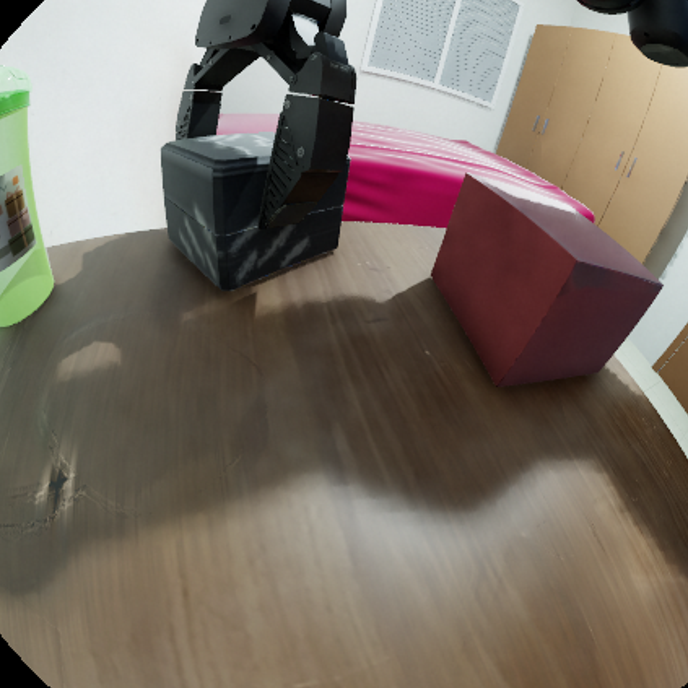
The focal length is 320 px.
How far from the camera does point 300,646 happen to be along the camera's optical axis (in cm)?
7.2

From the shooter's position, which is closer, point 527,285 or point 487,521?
point 487,521

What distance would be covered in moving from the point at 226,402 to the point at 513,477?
5.39 inches

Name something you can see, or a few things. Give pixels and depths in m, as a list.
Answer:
- red box [535, 265]: 0.132 m

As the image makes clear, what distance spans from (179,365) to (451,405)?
0.14 m

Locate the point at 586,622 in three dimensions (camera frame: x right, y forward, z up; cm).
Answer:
(10.2, 7.3, -12.3)

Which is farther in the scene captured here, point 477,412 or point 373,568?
point 477,412

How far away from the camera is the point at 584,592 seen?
0.275 feet

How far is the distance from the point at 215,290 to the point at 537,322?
185 mm

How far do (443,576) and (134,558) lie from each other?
0.375 ft

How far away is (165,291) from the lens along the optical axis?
18.5cm

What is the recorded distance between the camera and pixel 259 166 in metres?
0.15

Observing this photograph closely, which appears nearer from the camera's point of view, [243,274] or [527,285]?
[527,285]

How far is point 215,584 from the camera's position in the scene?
3.29 inches

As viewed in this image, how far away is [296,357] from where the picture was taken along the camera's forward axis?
0.16m

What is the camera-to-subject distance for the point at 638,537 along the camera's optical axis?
0.10 metres

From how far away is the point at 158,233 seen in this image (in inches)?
9.33

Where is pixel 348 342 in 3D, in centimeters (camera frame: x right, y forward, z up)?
(0.3, 17.7, 0.1)
